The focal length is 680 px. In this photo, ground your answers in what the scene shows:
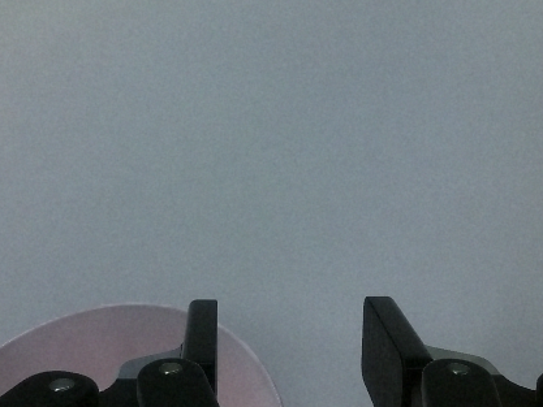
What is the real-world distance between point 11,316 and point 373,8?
0.30 m

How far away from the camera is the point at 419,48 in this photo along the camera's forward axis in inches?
15.83

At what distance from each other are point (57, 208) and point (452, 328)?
0.698 ft

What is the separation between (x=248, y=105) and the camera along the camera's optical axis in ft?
1.30

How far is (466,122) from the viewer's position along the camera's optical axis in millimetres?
337

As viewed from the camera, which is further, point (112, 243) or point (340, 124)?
point (340, 124)

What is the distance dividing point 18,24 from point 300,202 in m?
0.40

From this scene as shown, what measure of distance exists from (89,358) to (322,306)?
0.09 meters

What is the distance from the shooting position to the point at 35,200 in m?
0.37

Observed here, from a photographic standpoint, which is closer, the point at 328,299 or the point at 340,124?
the point at 328,299

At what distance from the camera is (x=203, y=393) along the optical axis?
0.373ft

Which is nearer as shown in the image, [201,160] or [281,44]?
[201,160]

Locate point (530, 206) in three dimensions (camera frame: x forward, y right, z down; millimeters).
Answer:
(285, 105, 1)

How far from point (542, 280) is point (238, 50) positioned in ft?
0.87

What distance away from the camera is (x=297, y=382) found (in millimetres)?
242

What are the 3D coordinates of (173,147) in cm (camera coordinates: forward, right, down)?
(37.8, -5.5, -3.1)

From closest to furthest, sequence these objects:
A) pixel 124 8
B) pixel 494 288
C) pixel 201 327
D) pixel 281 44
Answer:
pixel 201 327
pixel 494 288
pixel 281 44
pixel 124 8

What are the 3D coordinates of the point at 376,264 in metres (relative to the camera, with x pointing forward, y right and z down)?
(0.278, 0.042, 0.025)

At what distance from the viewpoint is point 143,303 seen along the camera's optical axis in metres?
0.22

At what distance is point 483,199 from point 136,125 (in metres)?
0.21

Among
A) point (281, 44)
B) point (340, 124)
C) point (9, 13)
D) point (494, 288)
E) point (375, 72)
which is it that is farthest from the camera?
point (9, 13)

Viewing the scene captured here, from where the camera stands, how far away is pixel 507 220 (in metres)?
0.28

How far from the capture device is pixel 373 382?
15.9cm
